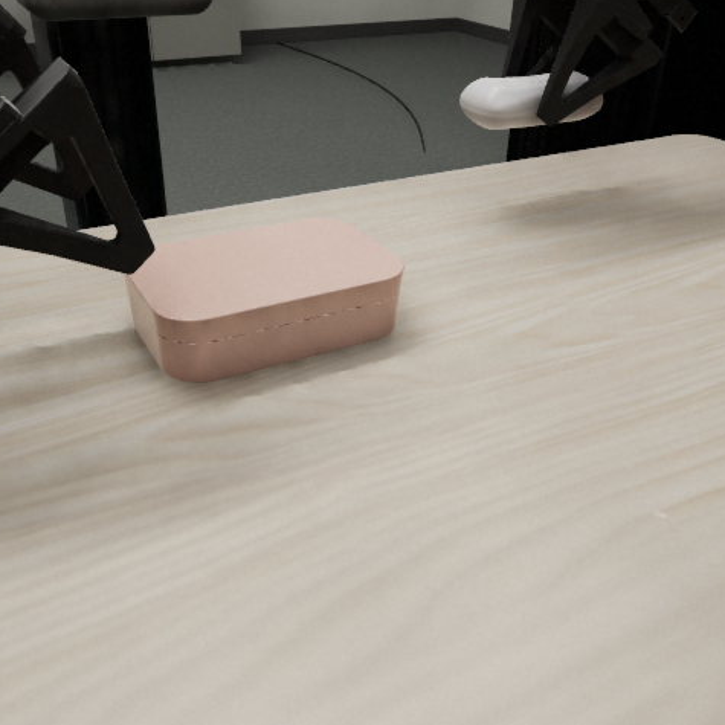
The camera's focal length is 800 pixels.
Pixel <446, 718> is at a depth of 217mm.
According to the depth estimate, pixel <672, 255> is 493mm from the camera.
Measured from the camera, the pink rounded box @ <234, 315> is 343mm away.
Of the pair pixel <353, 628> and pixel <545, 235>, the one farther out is pixel <545, 235>.
